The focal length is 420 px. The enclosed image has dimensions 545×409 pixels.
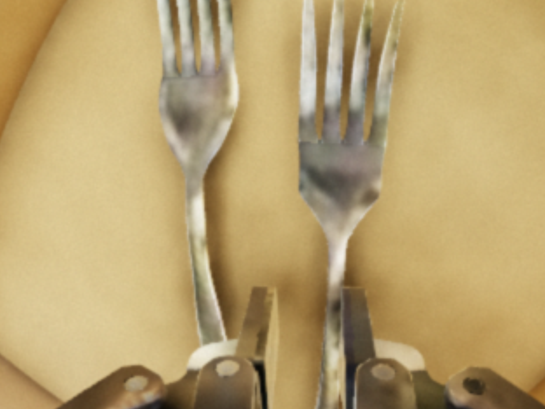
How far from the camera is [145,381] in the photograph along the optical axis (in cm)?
8.0

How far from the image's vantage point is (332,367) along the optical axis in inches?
5.37

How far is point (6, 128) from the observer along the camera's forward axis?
137 millimetres

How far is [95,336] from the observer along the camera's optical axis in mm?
159

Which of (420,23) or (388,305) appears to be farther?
(388,305)

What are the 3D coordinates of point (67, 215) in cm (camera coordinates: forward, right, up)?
(14.4, -7.6, -0.3)

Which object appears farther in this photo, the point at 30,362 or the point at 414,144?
the point at 30,362

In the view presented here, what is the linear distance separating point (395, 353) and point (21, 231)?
14.3 centimetres

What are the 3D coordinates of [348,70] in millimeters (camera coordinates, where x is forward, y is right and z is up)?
(120, 22, 40)

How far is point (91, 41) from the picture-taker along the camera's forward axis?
4.93 inches

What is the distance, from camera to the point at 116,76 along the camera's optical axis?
0.128m

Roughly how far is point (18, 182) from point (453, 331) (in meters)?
0.173

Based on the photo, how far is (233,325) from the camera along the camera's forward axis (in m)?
0.149

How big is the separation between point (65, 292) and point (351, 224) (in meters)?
0.114

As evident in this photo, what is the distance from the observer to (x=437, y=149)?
0.123 metres

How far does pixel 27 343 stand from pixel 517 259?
208mm

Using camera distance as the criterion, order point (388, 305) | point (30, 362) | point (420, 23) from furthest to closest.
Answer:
point (30, 362), point (388, 305), point (420, 23)

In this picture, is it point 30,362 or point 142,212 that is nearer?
point 142,212

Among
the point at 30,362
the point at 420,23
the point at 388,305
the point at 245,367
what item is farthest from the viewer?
the point at 30,362

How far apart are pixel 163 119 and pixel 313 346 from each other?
94 mm

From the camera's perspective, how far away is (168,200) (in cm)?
13.8

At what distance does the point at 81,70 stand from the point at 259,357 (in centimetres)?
10.7

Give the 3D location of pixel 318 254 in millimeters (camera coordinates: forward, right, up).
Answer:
(137, 15, -16)
